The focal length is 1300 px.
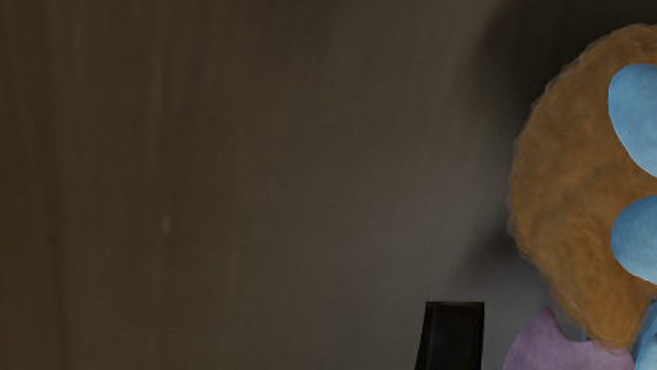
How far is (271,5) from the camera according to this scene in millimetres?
201

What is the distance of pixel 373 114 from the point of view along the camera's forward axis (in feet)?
0.705

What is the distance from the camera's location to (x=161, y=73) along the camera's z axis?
0.214m

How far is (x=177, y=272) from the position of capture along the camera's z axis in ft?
0.814

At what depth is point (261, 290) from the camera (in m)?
0.249

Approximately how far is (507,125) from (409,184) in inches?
0.87

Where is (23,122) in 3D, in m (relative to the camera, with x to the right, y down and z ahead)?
(-0.051, -0.011, 0.225)

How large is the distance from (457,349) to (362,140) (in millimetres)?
79

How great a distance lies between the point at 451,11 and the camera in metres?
0.198

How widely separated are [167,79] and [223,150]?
17mm

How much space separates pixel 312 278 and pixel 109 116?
50mm

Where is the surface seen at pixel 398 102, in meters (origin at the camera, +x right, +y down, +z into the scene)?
(0.012, -0.014, 0.213)

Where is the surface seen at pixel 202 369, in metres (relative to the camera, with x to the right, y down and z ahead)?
(-0.025, 0.037, 0.268)

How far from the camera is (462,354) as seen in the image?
0.144m

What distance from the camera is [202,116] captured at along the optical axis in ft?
0.720

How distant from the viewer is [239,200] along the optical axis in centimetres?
23.3
